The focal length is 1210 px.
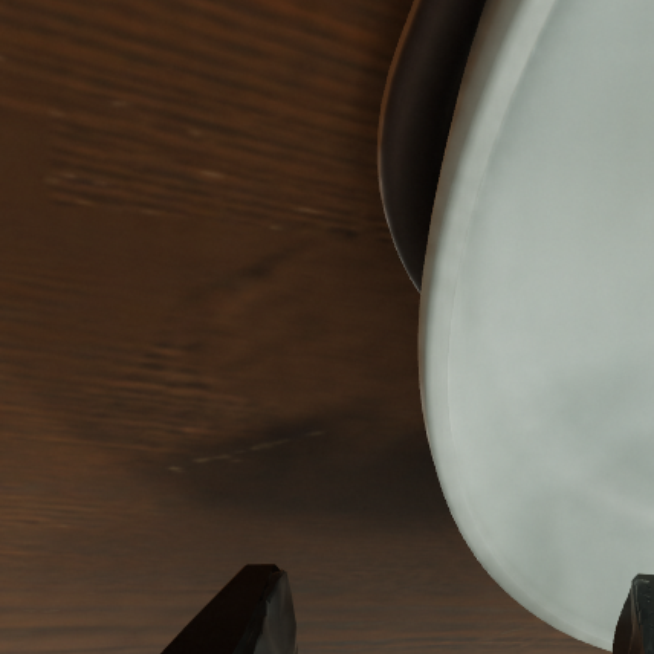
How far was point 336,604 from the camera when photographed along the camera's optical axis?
0.228 meters

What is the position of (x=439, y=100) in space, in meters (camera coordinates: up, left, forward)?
(0.020, -0.010, 0.110)

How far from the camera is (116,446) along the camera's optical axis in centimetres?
17.2

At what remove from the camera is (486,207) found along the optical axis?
12.1 centimetres

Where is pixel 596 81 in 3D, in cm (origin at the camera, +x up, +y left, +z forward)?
(2.3, -2.5, 11.5)

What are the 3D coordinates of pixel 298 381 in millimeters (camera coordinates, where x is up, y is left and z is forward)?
(-8, 4, 169)

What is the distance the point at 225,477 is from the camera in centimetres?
18.5

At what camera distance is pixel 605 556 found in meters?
0.161

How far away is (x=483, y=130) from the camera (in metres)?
0.090

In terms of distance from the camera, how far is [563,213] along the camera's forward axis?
0.412ft

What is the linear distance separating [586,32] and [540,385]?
0.048 m

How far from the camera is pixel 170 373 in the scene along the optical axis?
0.531 ft

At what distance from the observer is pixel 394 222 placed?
122mm
